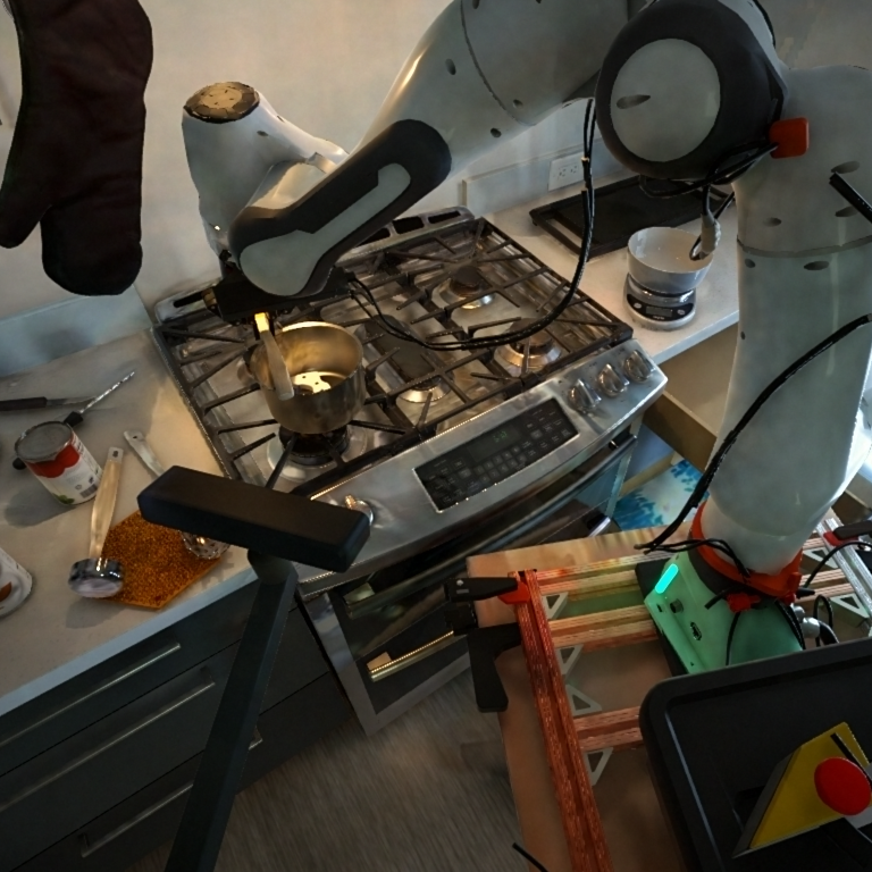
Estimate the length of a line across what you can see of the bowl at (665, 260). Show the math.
True size ~ 17.9 cm
Edge pixels: (626, 260), (712, 260)
Apparent size = 712 - 626 = 86 px
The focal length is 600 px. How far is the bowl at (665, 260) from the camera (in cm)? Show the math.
Depth = focal length * true size / apparent size = 600 * 17.9 / 86 = 124.9 cm
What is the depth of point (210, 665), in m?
1.012
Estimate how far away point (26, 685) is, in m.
0.759
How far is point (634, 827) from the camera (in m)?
0.687
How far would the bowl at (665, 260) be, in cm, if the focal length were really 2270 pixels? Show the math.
Depth = focal length * true size / apparent size = 2270 * 17.9 / 86 = 472.5 cm
